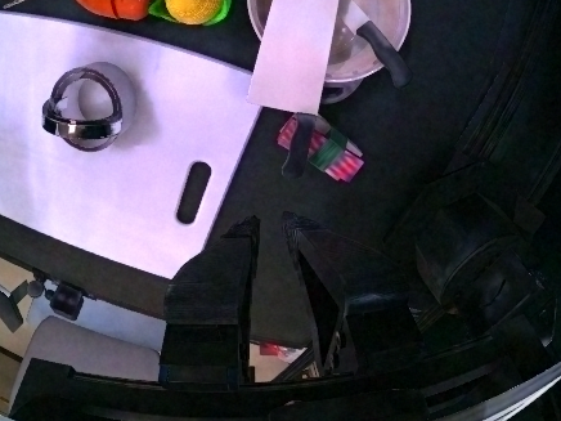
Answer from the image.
<question>Is the toy paring knife at (346, 8) nearer than 32 cm to the camera or not?
A: Yes B: No</question>
<answer>A: Yes</answer>
<question>Is the spot at pixel (126, 12) more in the foreground than the spot at pixel (530, 148)?
A: No B: Yes</question>
<answer>B: Yes</answer>
<question>Let me know whether the spot at pixel (378, 165) is farther from the camera than 70 cm.
A: Yes B: No</question>
<answer>B: No</answer>
<question>I'm trying to figure out if the spot at pixel (366, 142) or the spot at pixel (119, 34) is closer to the camera. Which?
A: the spot at pixel (366, 142) B: the spot at pixel (119, 34)</question>
<answer>B: the spot at pixel (119, 34)</answer>
<question>What distance is the spot at pixel (385, 1) from the camera at?
A: 13.3 cm B: 26.2 cm C: 18.6 cm D: 36.8 cm</question>
<answer>C: 18.6 cm</answer>
<question>Quick one: depth of the spot at pixel (434, 319)?
A: 47.2 cm B: 102.0 cm</question>
<answer>A: 47.2 cm</answer>
